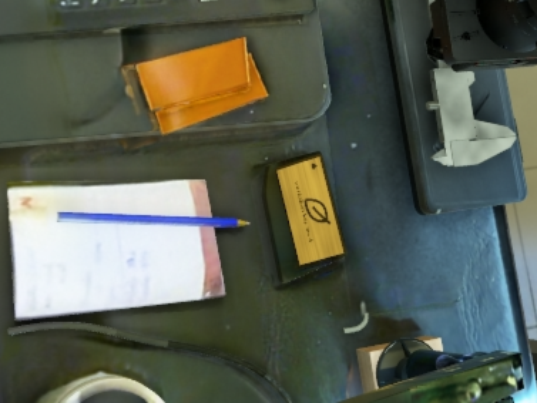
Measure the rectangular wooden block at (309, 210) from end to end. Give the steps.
Physical size: about 7.4 cm
Edges: (297, 161), (322, 259)
Apparent size = sqrt((322 - 297)^2 + (259 - 161)^2) = 101 px
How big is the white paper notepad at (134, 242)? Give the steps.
Physical size: about 14.1 cm
Edges: (11, 250), (215, 238)
Apparent size = sqrt((215 - 11)^2 + (250 - 238)^2) = 204 px
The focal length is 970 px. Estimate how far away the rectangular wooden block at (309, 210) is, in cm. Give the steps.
Depth = focal length * physical size / apparent size = 970 * 7.4 / 101 = 71.1 cm
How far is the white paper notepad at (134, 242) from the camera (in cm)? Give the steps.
Depth = focal length * physical size / apparent size = 970 * 14.1 / 204 = 67.0 cm
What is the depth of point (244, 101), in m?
0.694
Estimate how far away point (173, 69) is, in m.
0.680
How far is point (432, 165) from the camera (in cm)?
73.1
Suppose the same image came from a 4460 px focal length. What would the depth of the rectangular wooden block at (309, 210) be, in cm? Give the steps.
Depth = focal length * physical size / apparent size = 4460 * 7.4 / 101 = 326.8 cm
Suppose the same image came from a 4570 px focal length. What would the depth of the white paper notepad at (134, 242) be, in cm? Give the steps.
Depth = focal length * physical size / apparent size = 4570 * 14.1 / 204 = 315.9 cm
